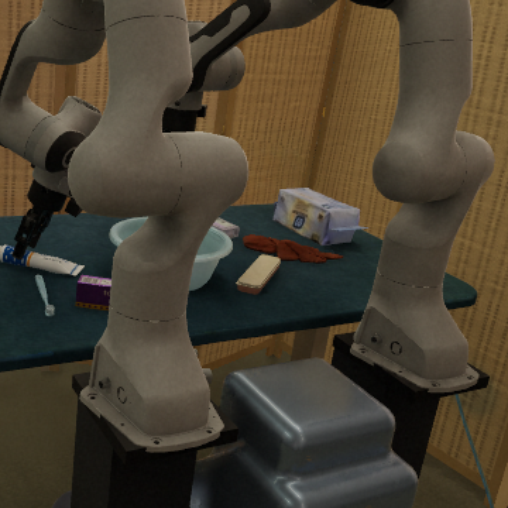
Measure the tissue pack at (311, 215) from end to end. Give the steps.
Actual size ≈ 22.2 cm
Edge pixels: (278, 201), (353, 233)
Size in pixels = sqrt((353 - 278)^2 + (233 - 201)^2) = 82 px
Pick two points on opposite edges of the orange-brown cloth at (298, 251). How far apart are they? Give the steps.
Actual size ≈ 22.8 cm
Edge pixels: (244, 243), (338, 258)
Size in pixels = sqrt((338 - 244)^2 + (258 - 243)^2) = 95 px
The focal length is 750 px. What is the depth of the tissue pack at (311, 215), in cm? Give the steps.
Distance = focal length * actual size / size in pixels = 750 * 22.2 / 82 = 203.0 cm
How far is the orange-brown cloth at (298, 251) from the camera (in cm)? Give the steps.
Distance = focal length * actual size / size in pixels = 750 * 22.8 / 95 = 180.0 cm
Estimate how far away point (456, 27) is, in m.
1.136
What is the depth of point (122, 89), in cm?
95.3
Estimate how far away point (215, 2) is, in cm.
223.6
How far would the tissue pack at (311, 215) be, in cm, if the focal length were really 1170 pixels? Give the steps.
Distance = focal length * actual size / size in pixels = 1170 * 22.2 / 82 = 316.8 cm
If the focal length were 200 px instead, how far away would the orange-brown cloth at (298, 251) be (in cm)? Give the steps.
Distance = focal length * actual size / size in pixels = 200 * 22.8 / 95 = 48.0 cm
